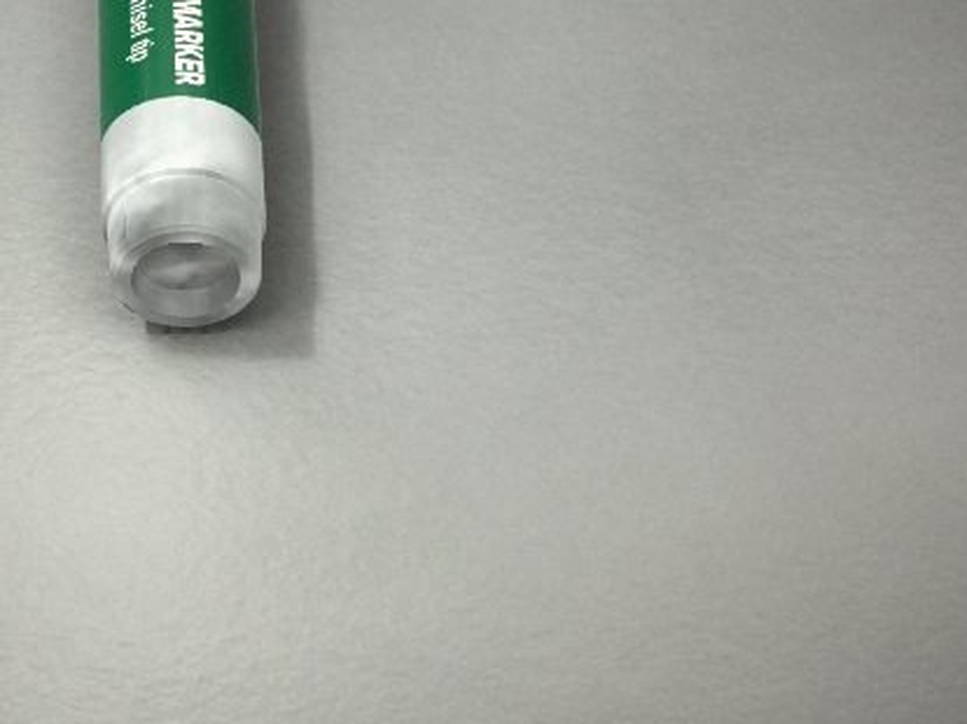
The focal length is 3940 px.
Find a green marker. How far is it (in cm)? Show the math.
Pixel: (185, 209)
Edges: (98, 59), (256, 56)
Span in the image = √((256 − 98)² + (59 − 56)²) = 158 px
Real span ≈ 1.9 cm
Distance = focal length × real span / span in the image = 3940 × 1.9 / 158 = 47.4 cm
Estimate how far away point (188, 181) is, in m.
0.447
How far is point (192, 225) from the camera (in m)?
0.443
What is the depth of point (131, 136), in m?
0.455
